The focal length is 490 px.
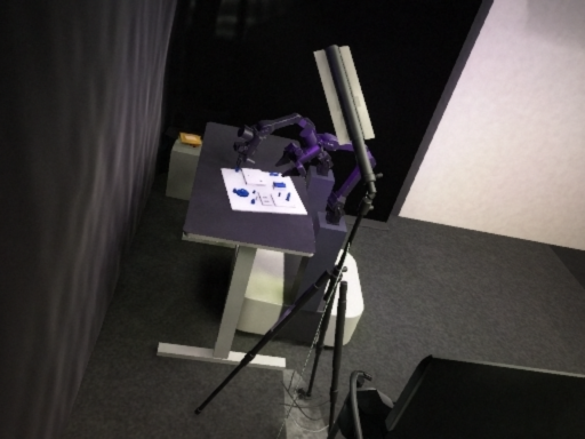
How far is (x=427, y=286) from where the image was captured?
3694 millimetres

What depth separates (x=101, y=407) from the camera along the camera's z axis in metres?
2.266

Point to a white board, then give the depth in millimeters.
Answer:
[263, 205], 2406 millimeters

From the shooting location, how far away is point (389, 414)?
4.617 feet

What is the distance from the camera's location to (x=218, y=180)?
2.513m

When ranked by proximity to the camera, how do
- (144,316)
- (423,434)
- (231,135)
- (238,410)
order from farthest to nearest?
(231,135) > (144,316) > (238,410) > (423,434)

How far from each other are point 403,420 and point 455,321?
2.222 metres

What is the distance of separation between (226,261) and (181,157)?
87.6 centimetres

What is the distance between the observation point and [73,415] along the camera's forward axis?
7.227 ft

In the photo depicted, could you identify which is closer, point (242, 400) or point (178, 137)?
point (242, 400)

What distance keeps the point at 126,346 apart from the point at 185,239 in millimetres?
1007

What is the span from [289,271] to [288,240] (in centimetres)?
75.2

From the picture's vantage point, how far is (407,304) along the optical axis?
3.452m

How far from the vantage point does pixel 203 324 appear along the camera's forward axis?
2.836m

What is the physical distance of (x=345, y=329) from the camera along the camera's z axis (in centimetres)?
281.5

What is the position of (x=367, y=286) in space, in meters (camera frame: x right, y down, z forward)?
(0.535, 0.478, 3.509)

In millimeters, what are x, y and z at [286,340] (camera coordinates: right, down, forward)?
(-37, 711, 2894)

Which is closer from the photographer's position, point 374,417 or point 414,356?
point 374,417

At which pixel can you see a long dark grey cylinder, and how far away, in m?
(351, 102), 1.764 m
